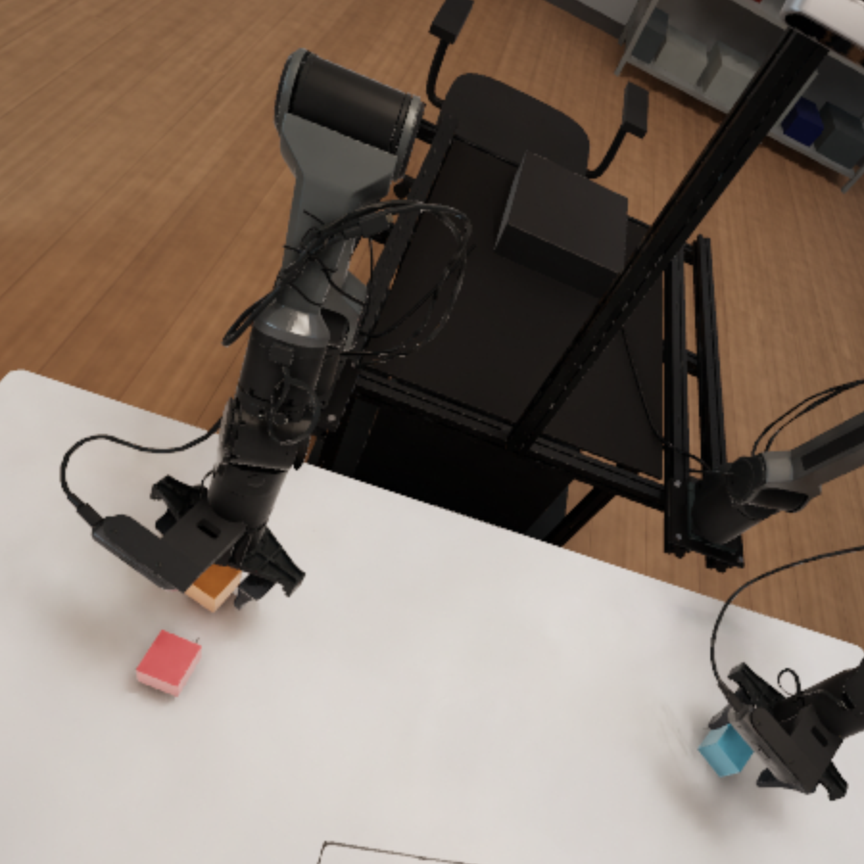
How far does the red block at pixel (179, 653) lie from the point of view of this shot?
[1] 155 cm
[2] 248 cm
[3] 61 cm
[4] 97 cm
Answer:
3
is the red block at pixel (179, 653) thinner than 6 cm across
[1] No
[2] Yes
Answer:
2
